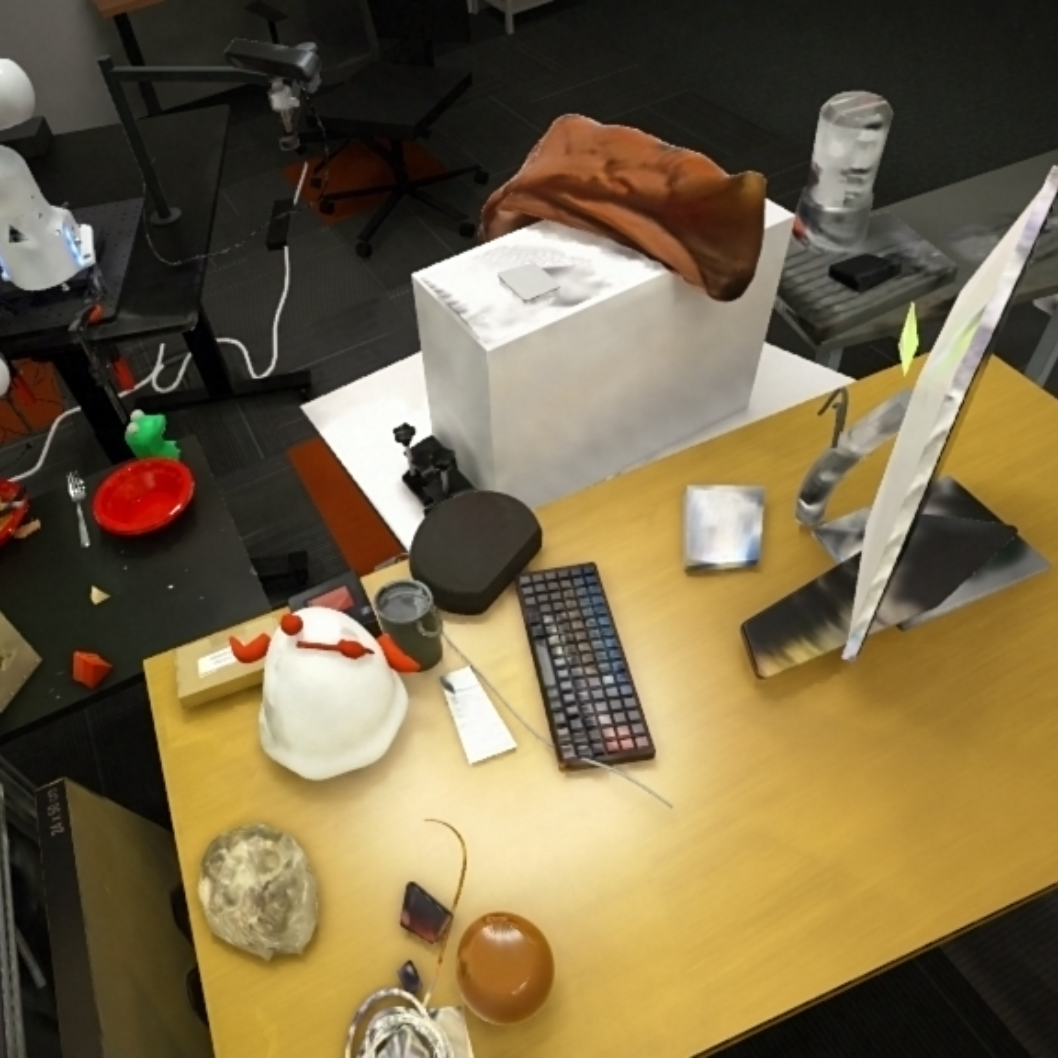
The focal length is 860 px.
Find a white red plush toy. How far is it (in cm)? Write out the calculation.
Position in the image: (327, 680)
Opposite edges: (309, 607), (360, 767)
Size in the image = √((360 − 309)² + (767 − 607)²) = 168 px
True size ≈ 21.8 cm
Depth = focal length × true size / size in the image = 860 × 21.8 / 168 = 111.6 cm
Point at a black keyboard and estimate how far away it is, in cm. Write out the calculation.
Position in the image: (555, 610)
Opposite edges: (536, 678), (626, 656)
Size in the image = √((626 − 536)² + (678 − 656)²) = 93 px
True size ≈ 12.7 cm
Depth = focal length × true size / size in the image = 860 × 12.7 / 93 = 117.4 cm
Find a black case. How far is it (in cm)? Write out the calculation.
Position in the image: (456, 542)
Opposite edges: (430, 510), (510, 582)
Size in the image = √((510 − 430)² + (582 − 510)²) = 108 px
True size ≈ 17.1 cm
Depth = focal length × true size / size in the image = 860 × 17.1 / 108 = 136.2 cm
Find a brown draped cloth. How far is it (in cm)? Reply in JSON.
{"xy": [643, 210], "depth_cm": 128.3}
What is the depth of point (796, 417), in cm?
147.4
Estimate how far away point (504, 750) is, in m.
1.137
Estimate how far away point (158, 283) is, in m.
1.713
